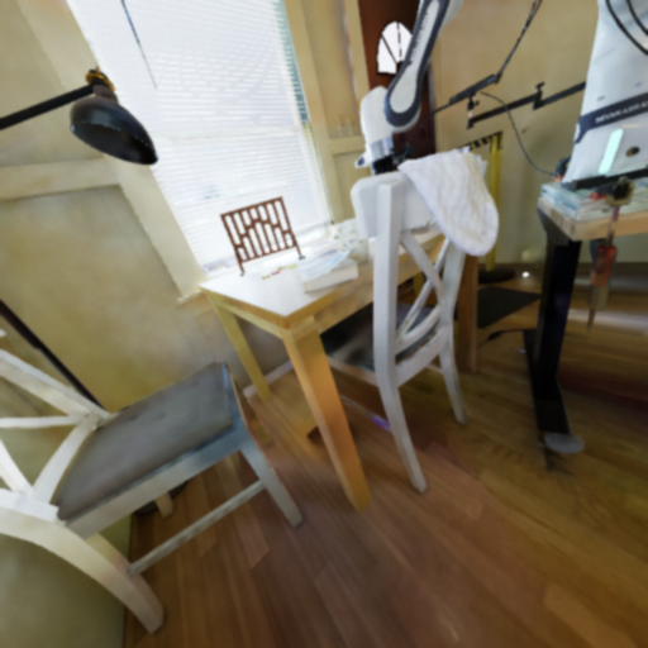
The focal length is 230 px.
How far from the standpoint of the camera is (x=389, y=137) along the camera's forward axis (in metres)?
0.732

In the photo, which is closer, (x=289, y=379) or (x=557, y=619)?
(x=557, y=619)

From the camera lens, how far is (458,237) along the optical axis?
40.4 centimetres

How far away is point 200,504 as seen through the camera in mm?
908

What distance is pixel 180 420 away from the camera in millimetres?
585

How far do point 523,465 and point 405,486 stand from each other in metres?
0.384

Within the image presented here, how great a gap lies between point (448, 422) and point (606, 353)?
808mm

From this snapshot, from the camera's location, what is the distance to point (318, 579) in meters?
0.633

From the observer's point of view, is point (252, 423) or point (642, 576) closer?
point (642, 576)

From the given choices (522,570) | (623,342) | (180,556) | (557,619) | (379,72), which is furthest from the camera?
(379,72)

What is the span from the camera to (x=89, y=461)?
0.551 meters

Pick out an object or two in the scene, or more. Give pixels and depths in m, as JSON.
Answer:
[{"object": "white chair", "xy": [133, 457], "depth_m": 0.521}, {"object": "book", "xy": [319, 277], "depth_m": 0.480}, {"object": "white cloth", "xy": [475, 230], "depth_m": 0.418}, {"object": "brown rack", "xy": [262, 204], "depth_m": 0.916}]

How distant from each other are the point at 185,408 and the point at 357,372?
1.639 ft

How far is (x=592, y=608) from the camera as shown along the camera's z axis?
0.483 meters

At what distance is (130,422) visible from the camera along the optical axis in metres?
0.646

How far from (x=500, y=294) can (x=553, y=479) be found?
54.47 inches

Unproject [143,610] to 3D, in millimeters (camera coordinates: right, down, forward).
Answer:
(-473, 752, 595)

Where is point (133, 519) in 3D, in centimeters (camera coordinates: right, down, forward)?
(-75.7, 77.7, 90.1)
